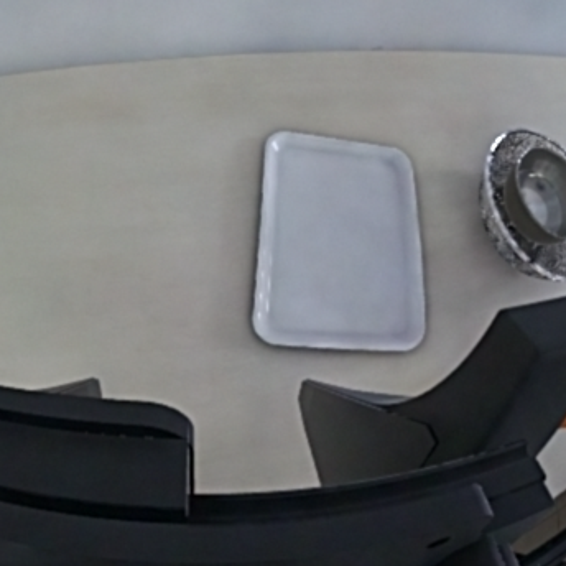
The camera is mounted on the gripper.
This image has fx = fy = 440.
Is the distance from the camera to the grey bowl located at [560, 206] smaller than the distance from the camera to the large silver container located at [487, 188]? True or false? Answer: false
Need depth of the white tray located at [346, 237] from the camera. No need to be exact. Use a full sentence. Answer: As far as I can tell, the white tray located at [346, 237] is 50 cm from the camera.
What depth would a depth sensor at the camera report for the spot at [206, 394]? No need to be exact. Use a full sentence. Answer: The estimated depth of the spot at [206, 394] from the camera is 43 cm.
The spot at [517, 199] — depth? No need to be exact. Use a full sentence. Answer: The distance between the camera and the spot at [517, 199] comes out to 51 cm.
